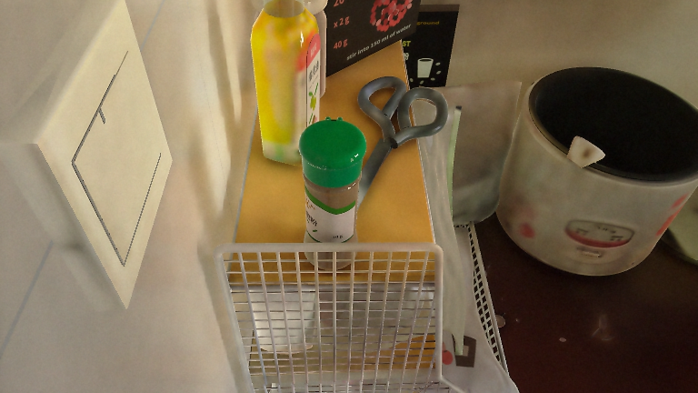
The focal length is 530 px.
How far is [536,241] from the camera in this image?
79.4cm

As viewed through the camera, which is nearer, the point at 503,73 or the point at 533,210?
the point at 533,210

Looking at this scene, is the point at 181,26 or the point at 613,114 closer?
the point at 181,26

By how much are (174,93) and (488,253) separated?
2.150ft

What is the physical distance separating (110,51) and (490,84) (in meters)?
0.64

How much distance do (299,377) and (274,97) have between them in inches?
10.05

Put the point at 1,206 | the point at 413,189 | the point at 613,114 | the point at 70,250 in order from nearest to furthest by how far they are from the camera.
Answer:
1. the point at 1,206
2. the point at 70,250
3. the point at 413,189
4. the point at 613,114

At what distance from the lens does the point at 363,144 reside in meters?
0.32

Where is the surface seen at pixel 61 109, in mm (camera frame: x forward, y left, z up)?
(150, 82, 25)

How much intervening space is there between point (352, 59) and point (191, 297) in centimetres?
33.5

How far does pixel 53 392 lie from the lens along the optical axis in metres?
0.17

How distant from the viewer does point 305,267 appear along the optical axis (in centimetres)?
38.4

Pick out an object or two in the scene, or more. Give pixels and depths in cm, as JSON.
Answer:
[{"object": "green-capped seasoning bottle", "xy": [336, 158], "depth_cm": 30.6}, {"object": "dark grey scissors", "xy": [370, 109], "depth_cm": 50.3}, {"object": "white floral rice cooker", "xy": [535, 183], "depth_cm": 74.4}]

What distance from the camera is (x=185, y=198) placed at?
32.1 cm

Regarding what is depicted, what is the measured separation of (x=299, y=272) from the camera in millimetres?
367

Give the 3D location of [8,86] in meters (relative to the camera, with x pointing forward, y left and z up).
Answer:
(0.145, 0.094, 0.030)

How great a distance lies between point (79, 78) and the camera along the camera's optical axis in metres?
0.16

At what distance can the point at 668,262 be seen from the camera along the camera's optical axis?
2.770ft
